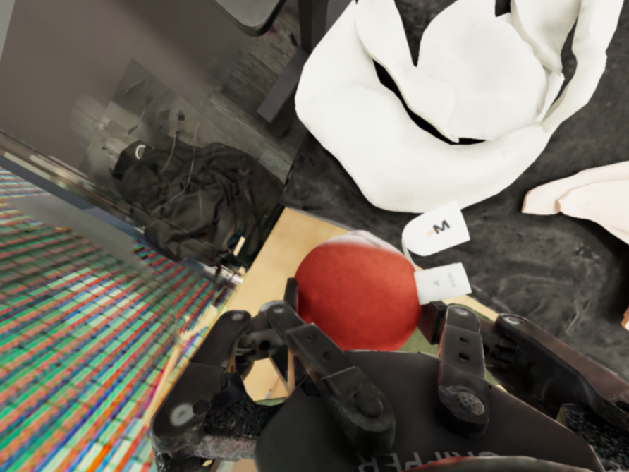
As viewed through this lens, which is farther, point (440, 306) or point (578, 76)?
point (578, 76)

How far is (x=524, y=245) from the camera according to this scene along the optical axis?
0.284 meters

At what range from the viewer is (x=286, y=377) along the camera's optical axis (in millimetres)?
94

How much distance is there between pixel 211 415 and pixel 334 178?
0.228 m

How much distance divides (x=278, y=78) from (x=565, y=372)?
1.141m

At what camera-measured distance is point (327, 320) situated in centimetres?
12.6

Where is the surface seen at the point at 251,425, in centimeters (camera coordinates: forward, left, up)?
(6.3, 1.8, -5.2)

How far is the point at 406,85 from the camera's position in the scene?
0.710 feet

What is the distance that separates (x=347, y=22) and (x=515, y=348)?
27.1 cm

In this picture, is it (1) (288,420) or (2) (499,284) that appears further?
(2) (499,284)

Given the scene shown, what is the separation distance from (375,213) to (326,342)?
0.679 ft

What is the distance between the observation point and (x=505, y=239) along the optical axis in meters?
0.281

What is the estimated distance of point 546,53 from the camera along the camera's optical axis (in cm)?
20.3

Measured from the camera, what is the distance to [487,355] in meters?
0.109

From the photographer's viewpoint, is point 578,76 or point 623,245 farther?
point 623,245

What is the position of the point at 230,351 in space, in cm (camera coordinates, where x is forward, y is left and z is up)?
(8.6, 3.2, -4.3)

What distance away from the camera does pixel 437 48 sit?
0.210 metres

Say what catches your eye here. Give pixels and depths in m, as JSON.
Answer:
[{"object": "white cloth", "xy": [473, 82], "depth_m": 0.207}]
